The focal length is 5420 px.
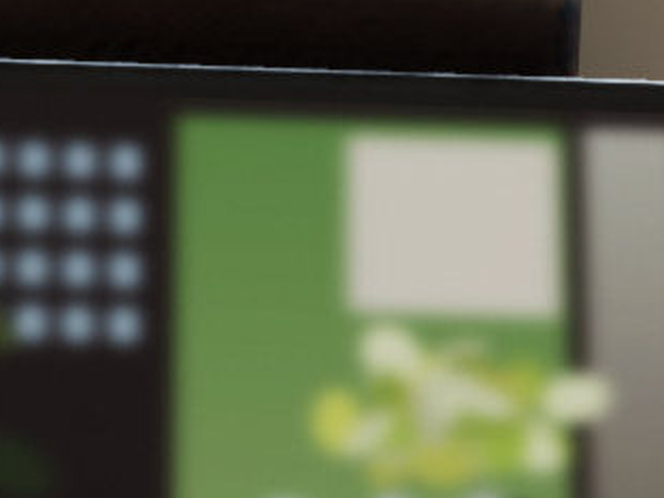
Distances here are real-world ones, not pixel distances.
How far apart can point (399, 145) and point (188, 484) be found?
0.039 meters

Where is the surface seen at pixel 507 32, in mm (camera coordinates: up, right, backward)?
(21, 17, -516)

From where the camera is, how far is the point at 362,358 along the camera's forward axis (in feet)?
1.634

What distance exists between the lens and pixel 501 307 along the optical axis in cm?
50.1

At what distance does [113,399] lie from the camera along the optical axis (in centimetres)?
49.4

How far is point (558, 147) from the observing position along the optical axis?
19.95 inches

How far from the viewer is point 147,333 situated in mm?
497

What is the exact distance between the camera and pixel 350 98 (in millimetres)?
507

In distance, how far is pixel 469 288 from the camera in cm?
50.1

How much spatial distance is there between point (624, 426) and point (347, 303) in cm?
2.8

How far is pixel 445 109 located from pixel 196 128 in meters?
0.023

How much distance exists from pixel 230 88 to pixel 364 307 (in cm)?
2.5

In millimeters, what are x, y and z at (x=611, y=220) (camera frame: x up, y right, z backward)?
(3, 26, -505)

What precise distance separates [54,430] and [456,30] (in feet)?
0.187

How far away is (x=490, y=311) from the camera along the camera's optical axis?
19.71 inches

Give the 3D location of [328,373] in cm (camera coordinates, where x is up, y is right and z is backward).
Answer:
(-1.1, 0.0, -49.7)

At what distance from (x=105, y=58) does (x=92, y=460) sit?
0.042 m

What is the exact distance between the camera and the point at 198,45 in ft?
1.683
